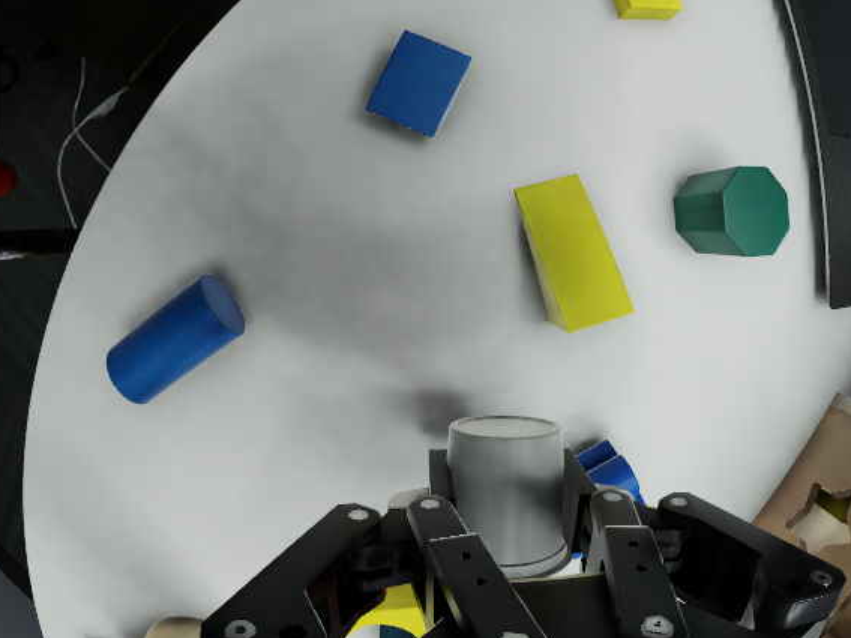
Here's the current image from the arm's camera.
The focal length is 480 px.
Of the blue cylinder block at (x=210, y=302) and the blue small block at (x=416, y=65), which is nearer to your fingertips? the blue cylinder block
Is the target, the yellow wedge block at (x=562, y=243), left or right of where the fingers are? right
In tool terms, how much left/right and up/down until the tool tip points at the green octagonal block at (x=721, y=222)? right 9.1cm; up 9.3cm
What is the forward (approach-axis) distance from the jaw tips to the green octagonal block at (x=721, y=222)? 1.1cm
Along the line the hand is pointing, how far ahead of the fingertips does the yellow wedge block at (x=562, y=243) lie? 3.4cm
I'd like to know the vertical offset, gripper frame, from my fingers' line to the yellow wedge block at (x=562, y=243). up 8.2cm
